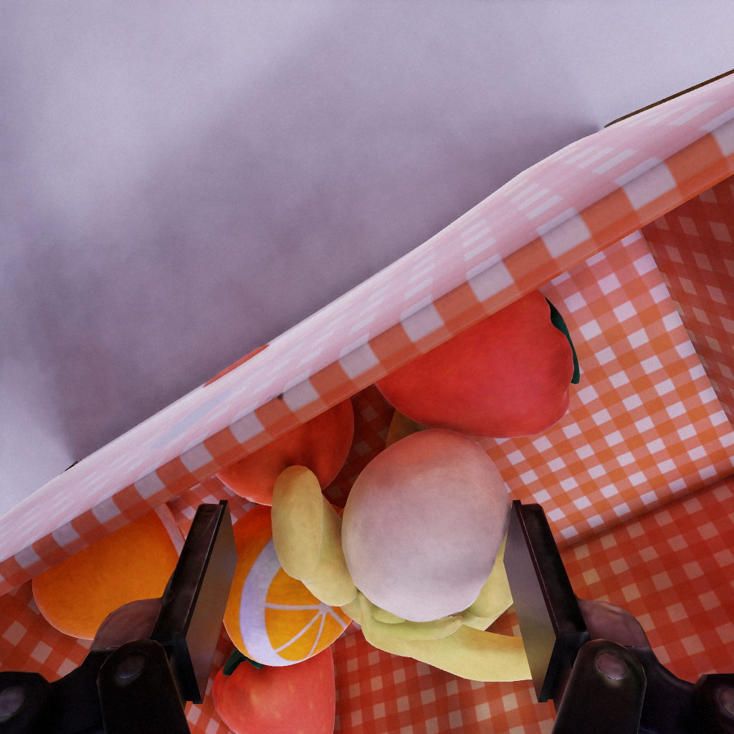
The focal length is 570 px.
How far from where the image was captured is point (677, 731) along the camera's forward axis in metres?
0.095

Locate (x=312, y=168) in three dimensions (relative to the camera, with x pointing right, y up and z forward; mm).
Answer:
(-16, 57, 164)

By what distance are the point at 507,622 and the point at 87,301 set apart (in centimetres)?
18.9

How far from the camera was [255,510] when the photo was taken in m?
0.186

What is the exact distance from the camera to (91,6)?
0.147 meters

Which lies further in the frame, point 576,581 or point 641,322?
point 576,581

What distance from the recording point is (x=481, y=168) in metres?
0.163

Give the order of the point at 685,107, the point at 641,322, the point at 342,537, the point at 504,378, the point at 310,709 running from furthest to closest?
the point at 310,709 > the point at 641,322 > the point at 342,537 > the point at 504,378 > the point at 685,107

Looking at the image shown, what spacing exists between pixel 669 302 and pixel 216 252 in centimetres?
13.7

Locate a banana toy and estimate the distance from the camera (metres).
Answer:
(422, 546), 0.125 metres

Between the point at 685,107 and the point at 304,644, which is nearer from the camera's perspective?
the point at 685,107

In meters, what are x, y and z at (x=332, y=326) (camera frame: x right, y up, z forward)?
(-0.007, 0.008, 0.111)

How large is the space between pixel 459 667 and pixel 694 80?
6.72 inches

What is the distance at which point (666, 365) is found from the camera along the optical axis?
18.0 cm

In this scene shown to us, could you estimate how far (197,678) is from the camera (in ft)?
0.375

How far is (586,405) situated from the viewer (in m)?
0.189

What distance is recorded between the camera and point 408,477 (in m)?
0.126

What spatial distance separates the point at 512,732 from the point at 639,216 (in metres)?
0.190
